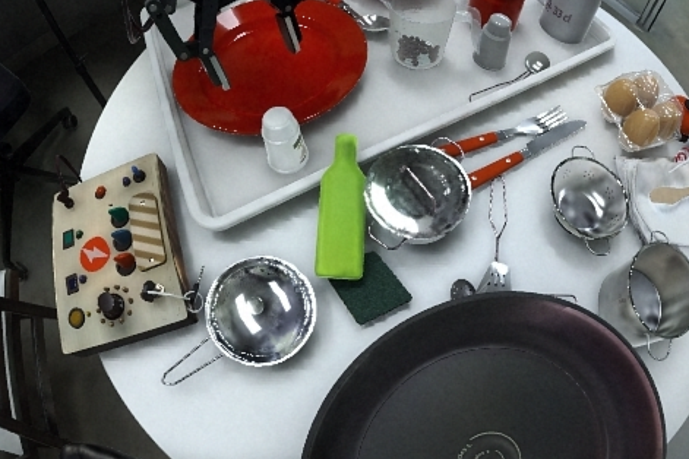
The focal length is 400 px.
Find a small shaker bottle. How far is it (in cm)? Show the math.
Position in the image: (293, 149)
Edge pixels: (268, 153), (303, 143)
Apparent size = √((303 - 268)² + (153 - 143)²) = 36 px
True size ≈ 3.8 cm
Depth = focal length · true size / apparent size = 400 · 3.8 / 36 = 42.2 cm
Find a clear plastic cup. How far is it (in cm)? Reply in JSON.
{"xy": [414, 5], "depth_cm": 49.3}
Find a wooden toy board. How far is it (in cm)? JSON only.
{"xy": [98, 284], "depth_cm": 33.6}
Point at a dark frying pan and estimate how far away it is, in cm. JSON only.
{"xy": [381, 449], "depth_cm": 28.5}
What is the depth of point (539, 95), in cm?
49.0
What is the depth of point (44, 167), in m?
1.312
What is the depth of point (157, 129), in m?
0.470
